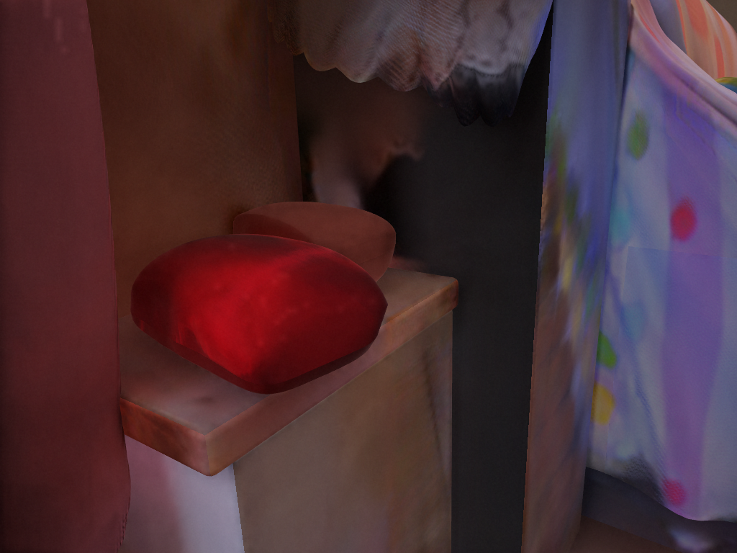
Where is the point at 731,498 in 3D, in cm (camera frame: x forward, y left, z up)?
(68.5, -44.1, -27.0)

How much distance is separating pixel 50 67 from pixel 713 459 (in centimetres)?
77.4

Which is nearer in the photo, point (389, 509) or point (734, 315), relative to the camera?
point (389, 509)

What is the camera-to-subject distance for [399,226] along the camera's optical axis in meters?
0.561

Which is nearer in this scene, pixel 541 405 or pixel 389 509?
pixel 389 509

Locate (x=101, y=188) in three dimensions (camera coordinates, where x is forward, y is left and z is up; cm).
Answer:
(30.4, 14.4, 4.7)

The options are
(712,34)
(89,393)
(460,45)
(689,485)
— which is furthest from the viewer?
(712,34)

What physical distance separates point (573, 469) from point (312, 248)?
1.742ft

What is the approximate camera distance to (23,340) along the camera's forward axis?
0.276m

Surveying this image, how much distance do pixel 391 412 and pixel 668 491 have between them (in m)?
0.478

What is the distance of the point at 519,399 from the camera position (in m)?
0.535

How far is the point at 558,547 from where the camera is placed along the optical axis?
722mm

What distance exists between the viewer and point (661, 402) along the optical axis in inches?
27.81

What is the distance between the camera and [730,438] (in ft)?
2.193

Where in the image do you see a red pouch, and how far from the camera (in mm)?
(295, 304), 318 mm

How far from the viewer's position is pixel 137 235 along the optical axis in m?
0.493

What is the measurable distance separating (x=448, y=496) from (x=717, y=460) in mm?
353

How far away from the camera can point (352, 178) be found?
0.579 m
